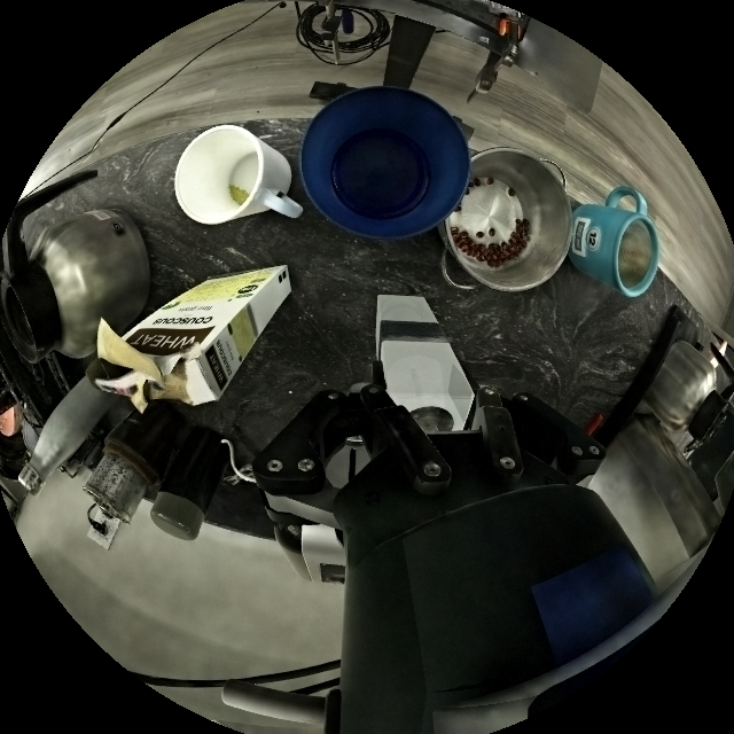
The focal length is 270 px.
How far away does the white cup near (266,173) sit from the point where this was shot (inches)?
Depth: 5.3 in.
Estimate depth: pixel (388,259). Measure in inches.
Pixel (388,259) sits about 9.4 in away.
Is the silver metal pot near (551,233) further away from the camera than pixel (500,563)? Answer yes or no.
Yes
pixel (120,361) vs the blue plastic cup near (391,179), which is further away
I think the blue plastic cup near (391,179).
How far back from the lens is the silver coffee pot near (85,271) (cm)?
Depth: 13.4 cm.
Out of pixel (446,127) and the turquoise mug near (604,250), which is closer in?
Pixel (446,127), by the look of it.
